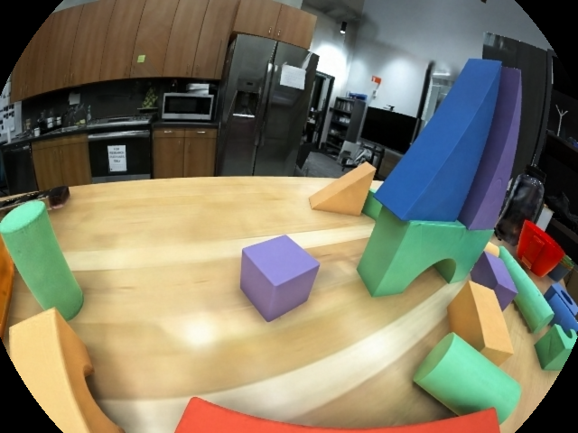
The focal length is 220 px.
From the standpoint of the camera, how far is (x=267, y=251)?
0.449ft

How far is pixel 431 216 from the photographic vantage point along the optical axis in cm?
13.6

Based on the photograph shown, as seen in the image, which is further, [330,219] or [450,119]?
[330,219]

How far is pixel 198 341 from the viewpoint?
10.6 centimetres

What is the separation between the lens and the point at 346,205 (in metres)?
0.288

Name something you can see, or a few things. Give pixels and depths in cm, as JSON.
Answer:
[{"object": "orange triangle block", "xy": [349, 193], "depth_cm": 28.0}, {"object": "dark water bottle", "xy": [524, 185], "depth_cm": 28.9}, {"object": "tall blue triangle block", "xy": [431, 160], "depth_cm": 12.3}, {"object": "standing green cylinder block", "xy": [64, 298], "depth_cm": 7.6}, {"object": "green arch block", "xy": [456, 251], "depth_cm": 15.9}, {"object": "purple block", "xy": [266, 273], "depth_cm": 11.9}]

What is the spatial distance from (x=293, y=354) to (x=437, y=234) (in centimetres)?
13.6

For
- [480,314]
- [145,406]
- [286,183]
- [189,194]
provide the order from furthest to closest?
1. [286,183]
2. [189,194]
3. [480,314]
4. [145,406]

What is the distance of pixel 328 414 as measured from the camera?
7.8 cm

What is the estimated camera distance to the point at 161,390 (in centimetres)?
7.2

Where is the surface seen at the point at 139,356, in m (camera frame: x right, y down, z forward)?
(-0.085, 0.080, 0.084)

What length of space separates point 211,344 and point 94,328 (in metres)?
0.082

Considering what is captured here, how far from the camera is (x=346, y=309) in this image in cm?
14.9

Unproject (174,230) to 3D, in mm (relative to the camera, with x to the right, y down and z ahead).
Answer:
(-114, 14, 194)

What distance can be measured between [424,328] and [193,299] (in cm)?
18.0

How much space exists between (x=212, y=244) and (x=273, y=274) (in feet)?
0.304

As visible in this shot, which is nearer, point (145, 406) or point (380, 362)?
point (145, 406)

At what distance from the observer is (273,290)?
0.115m
